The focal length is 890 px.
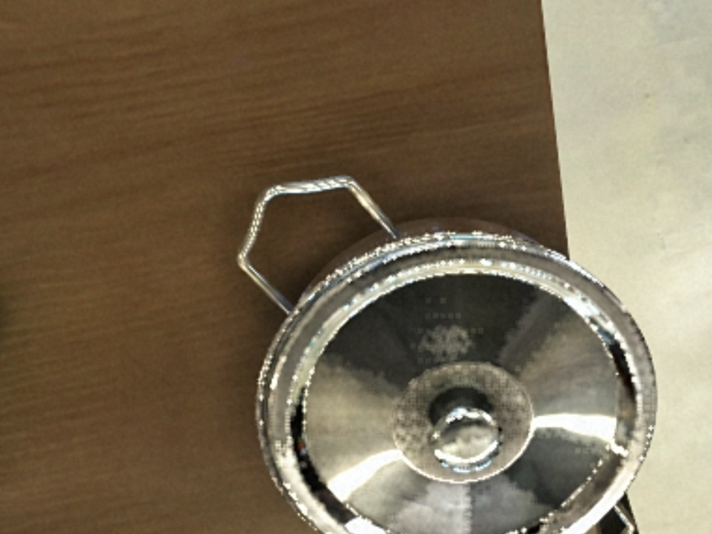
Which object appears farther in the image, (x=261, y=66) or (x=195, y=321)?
(x=195, y=321)

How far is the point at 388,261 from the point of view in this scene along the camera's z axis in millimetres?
210

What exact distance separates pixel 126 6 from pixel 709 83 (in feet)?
2.763

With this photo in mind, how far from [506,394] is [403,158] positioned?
66 millimetres

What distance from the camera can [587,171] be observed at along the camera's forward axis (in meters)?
0.966

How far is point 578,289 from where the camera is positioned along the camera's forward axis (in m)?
0.214

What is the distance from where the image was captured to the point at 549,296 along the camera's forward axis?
218 millimetres

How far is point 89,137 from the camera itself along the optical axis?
22.9 cm

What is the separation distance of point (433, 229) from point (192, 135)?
67mm

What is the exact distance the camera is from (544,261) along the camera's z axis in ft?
0.693

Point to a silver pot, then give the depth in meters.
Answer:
(456, 225), 0.228 meters

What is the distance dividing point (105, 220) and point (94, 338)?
0.117 ft

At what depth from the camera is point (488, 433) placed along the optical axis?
0.713 feet

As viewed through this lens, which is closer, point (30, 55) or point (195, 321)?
point (30, 55)

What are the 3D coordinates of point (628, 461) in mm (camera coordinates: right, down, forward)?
(70, 50, 233)

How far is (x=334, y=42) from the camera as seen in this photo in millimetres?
222

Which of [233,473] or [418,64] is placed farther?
[233,473]

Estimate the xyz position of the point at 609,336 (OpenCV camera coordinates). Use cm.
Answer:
(6.2, 1.7, 22.1)
